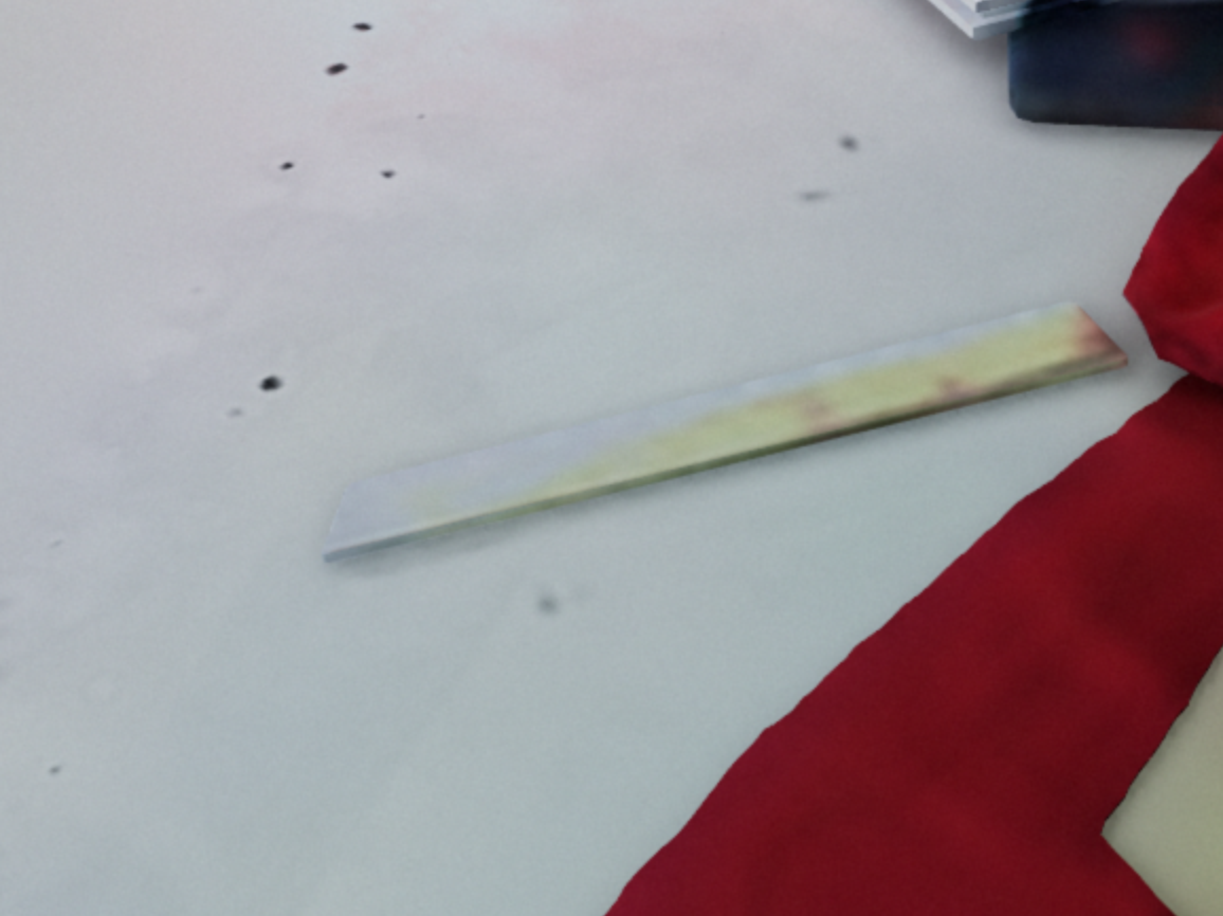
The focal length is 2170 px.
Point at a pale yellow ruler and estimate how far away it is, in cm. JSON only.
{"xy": [1008, 339], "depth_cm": 72.8}
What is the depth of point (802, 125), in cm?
83.2
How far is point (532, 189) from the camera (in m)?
0.80
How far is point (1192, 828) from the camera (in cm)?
58.1
